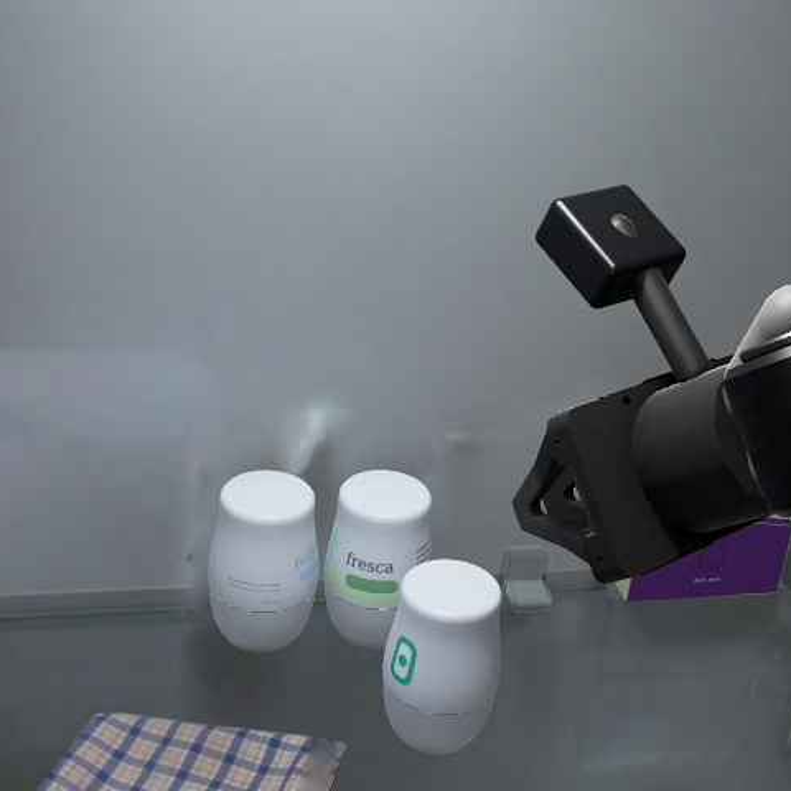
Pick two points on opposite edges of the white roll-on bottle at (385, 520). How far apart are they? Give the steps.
True span ≈ 7.0 cm
Endpoints: (367, 607), (396, 471)
Span in the image = √((396 − 367)² + (607 − 471)²) = 139 px
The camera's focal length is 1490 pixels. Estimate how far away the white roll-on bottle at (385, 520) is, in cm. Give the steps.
Depth = focal length × true span ÷ span in the image = 1490 × 7.0 ÷ 139 = 75.0 cm
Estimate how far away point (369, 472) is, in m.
0.75
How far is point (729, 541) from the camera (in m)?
0.82
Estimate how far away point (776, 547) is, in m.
0.83
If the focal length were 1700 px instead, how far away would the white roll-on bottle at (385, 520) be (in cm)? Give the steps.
Depth = focal length × true span ÷ span in the image = 1700 × 7.0 ÷ 139 = 85.6 cm
